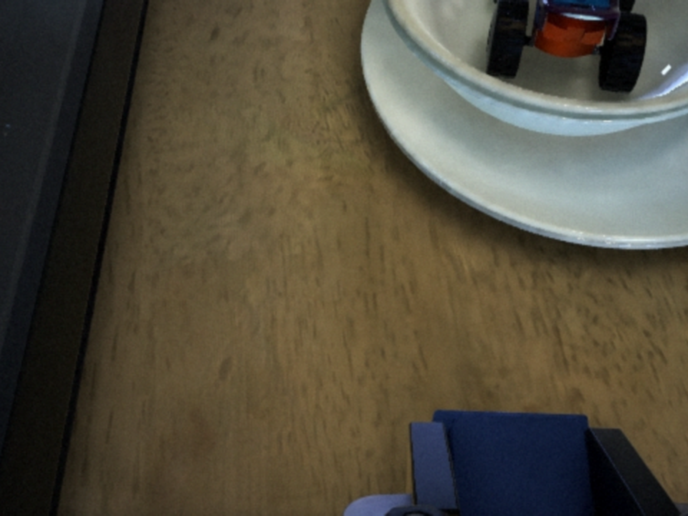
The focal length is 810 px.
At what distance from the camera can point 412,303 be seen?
0.850 feet

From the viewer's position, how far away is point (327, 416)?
0.782ft

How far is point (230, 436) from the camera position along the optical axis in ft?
0.773

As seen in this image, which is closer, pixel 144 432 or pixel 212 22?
pixel 144 432

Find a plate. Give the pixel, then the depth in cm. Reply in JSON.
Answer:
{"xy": [526, 228], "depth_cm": 25.4}

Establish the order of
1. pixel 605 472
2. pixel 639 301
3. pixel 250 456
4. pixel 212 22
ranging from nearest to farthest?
pixel 605 472 < pixel 250 456 < pixel 639 301 < pixel 212 22

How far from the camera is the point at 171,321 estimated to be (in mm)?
257

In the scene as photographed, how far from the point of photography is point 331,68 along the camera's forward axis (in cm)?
32.0

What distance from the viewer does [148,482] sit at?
0.229 m

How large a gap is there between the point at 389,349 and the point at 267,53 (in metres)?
0.139

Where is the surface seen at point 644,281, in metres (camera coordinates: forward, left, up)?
(0.262, -0.098, -0.008)

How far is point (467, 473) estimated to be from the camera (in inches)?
5.99

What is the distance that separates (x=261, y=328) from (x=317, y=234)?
0.040 metres

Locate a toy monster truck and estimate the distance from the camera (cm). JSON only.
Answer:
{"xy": [509, 25], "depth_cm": 27.3}

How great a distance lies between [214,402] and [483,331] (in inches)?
3.35

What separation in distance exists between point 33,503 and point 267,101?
17.3 cm

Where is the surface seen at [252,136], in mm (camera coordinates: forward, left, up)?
(300, 33, 44)

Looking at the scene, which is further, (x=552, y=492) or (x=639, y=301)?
(x=639, y=301)

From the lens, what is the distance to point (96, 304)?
0.858ft
